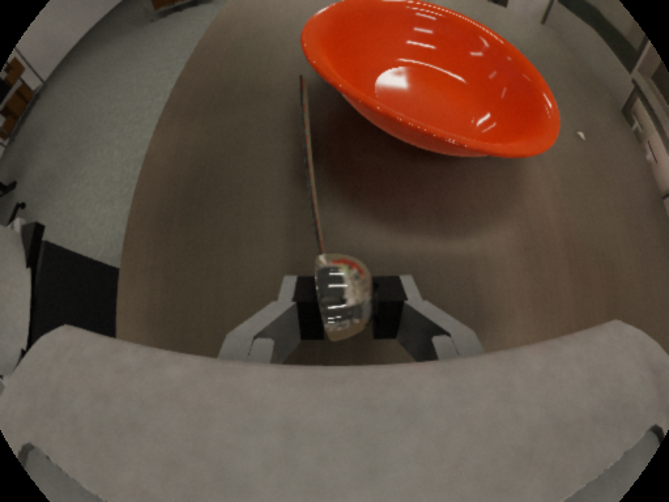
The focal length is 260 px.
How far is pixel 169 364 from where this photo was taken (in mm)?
45

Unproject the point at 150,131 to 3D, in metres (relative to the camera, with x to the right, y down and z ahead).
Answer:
(-1.000, -0.651, 1.074)

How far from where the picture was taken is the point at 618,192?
162mm

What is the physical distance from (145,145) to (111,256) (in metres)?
0.602

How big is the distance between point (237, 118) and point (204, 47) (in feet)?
0.481

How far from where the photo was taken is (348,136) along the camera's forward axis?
16.0 centimetres

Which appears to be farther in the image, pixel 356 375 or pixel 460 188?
pixel 460 188

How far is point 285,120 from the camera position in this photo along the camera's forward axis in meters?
0.164

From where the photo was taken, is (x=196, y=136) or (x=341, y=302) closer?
(x=341, y=302)

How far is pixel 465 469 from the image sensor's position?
2.7 cm

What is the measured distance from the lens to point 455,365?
47mm

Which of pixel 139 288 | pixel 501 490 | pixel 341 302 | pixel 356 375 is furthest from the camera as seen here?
pixel 139 288

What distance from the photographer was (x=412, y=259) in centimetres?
13.9

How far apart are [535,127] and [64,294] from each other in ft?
1.383

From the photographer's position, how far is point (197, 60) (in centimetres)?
19.1

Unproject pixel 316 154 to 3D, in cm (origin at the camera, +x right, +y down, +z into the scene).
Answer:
(-1.1, -6.0, 15.6)

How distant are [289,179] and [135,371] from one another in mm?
131
